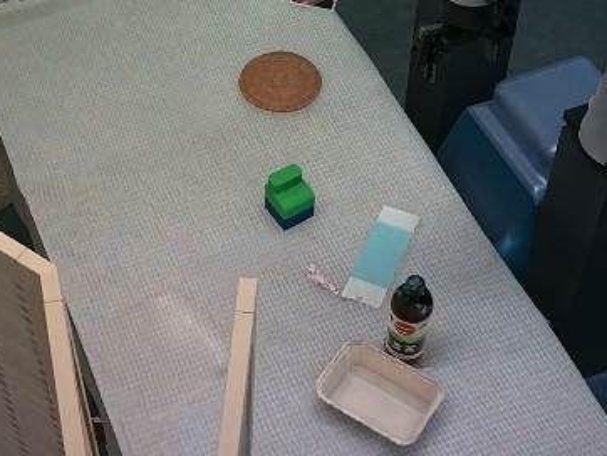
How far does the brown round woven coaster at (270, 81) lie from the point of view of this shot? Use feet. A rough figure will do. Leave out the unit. 8
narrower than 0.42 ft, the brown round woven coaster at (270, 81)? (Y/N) N
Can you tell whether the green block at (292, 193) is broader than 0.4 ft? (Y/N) N
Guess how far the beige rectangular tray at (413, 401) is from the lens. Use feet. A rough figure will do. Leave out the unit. 7
